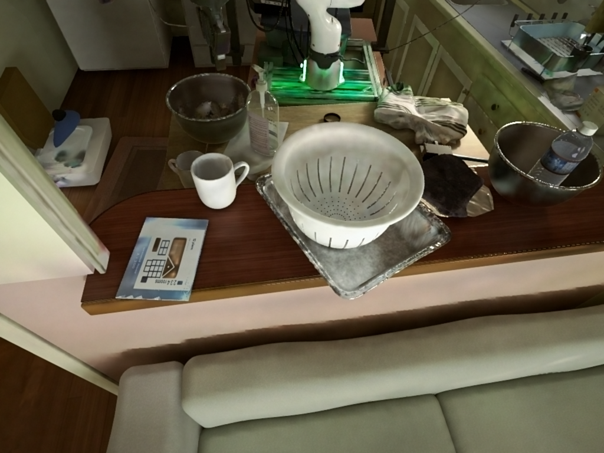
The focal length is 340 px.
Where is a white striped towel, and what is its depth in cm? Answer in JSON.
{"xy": [436, 128], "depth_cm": 114.2}
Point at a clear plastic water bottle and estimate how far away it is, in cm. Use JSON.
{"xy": [553, 161], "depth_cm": 68.9}
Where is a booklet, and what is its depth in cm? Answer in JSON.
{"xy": [167, 245], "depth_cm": 66.5}
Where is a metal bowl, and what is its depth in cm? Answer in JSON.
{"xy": [193, 108], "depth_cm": 114.0}
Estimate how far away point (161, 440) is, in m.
0.810
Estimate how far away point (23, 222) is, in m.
0.494
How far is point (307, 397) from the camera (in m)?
0.880
